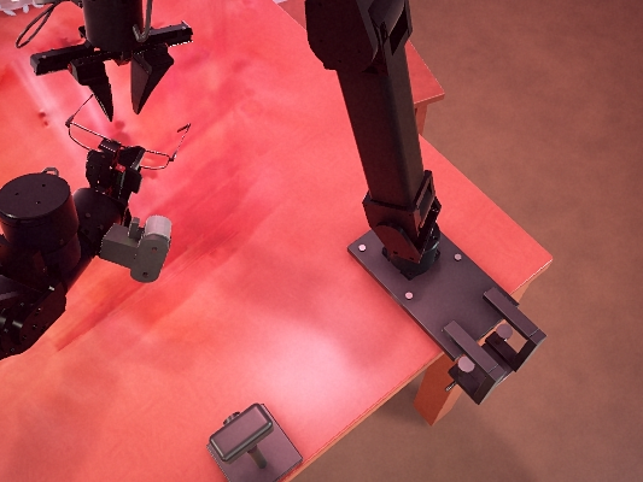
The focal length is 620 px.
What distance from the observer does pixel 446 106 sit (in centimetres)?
189.8

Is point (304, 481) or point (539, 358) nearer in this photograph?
point (304, 481)

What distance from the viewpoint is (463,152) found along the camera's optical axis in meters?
1.812

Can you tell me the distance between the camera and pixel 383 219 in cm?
68.8

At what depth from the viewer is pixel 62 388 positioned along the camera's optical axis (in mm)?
740

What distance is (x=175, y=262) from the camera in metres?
0.820

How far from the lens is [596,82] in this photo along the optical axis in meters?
1.927

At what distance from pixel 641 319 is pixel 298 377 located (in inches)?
45.34

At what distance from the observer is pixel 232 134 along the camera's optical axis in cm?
92.2

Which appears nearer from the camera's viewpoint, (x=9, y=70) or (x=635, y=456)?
(x=9, y=70)

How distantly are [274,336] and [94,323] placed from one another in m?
0.232

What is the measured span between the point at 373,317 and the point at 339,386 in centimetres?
9.7

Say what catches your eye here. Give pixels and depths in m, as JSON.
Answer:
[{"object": "glasses", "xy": [83, 141], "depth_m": 0.709}]

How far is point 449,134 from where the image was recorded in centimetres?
184.6

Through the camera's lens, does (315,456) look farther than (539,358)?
No

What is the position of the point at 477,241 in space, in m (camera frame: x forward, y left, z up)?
(0.821, -0.206, -0.001)

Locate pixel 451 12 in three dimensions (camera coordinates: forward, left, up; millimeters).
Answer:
(2098, -441, 774)

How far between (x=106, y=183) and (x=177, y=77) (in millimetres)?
409
